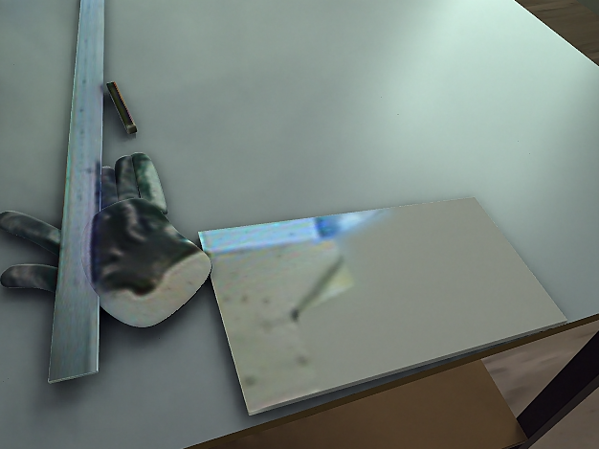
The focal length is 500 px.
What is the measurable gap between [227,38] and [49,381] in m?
0.495

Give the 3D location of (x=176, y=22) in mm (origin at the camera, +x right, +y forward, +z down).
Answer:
(-174, 705, -285)

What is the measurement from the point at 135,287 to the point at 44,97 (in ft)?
1.074

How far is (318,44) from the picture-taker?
0.669 meters

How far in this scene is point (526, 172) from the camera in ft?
1.669

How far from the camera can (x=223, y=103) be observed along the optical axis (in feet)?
1.909

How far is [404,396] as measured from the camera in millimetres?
909

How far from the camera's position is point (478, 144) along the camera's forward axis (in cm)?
53.8

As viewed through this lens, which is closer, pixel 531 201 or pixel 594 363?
pixel 531 201

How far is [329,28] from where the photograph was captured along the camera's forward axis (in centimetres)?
69.7

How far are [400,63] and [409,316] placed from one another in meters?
0.374

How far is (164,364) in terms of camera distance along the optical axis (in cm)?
37.2

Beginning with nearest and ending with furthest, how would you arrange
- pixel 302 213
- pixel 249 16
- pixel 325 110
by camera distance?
pixel 302 213 < pixel 325 110 < pixel 249 16

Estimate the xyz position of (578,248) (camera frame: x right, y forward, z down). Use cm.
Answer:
(24.8, 44.6, 2.1)

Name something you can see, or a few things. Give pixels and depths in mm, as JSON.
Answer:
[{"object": "metal ruler", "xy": [86, 126], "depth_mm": 535}, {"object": "off-white rectangular sheet", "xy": [460, 266], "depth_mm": 423}, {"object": "small dark bar", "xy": [111, 86], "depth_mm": 583}, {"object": "work glove", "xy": [136, 268], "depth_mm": 405}]

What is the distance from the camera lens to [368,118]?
1.856 ft

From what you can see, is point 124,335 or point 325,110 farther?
point 325,110

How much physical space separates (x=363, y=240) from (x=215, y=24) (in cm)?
43.1
